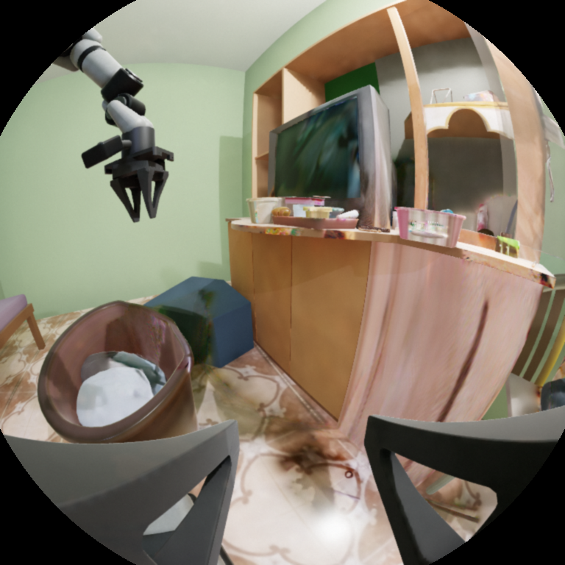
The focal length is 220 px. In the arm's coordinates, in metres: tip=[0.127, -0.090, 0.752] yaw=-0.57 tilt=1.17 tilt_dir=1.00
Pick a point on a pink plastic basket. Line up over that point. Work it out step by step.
Pink plastic basket: at (452, 239)
Going straight down, the gripper lands at: (285, 543)
Error right in the image ≈ 0.299 m
Error up in the image ≈ 0.271 m
Image right, in the arm's axes = (cos(yaw), sin(yaw)) = (cos(-0.57), sin(-0.57)) = (0.842, -0.540)
Image up, in the arm's axes = (-sin(yaw), cos(yaw)) = (0.540, 0.842)
Move = error right × image right + error up × image up = 0.299 × (0.842, -0.540) + 0.271 × (0.540, 0.842) = (0.398, 0.067) m
New position = tip + move = (0.127, -0.090) + (0.398, 0.067) = (0.525, -0.023) m
Length of the move = √(0.398² + 0.067²) = 0.404 m
Lined up already (within 0.02 m)? 0.404 ≥ 0.02, so no
